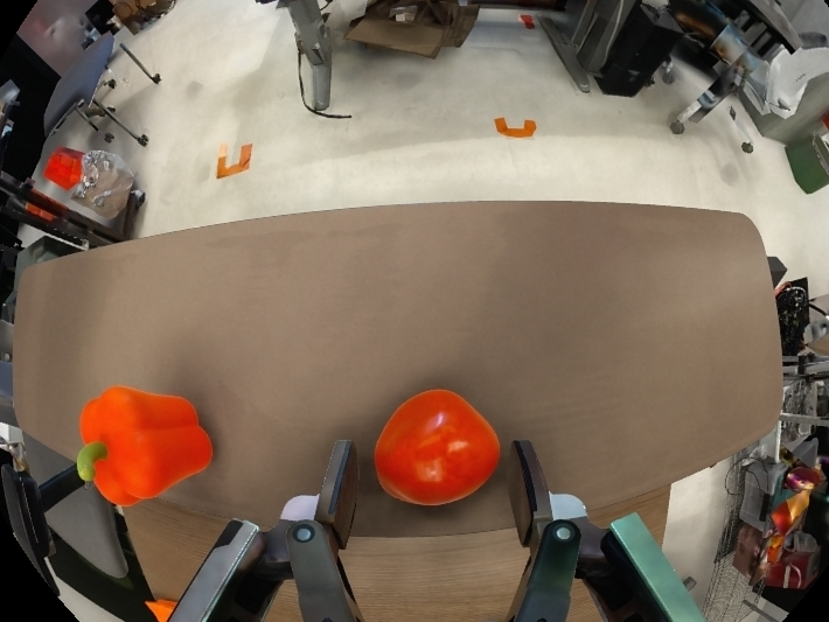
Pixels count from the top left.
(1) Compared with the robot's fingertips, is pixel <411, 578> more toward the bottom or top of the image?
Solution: bottom
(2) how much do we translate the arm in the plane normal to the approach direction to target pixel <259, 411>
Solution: left 78 mm, up 7 mm
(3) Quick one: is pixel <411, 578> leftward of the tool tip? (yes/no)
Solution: yes
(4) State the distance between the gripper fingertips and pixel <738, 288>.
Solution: 199 mm
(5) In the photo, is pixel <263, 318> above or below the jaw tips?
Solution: above
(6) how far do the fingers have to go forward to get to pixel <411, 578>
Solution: 24 mm
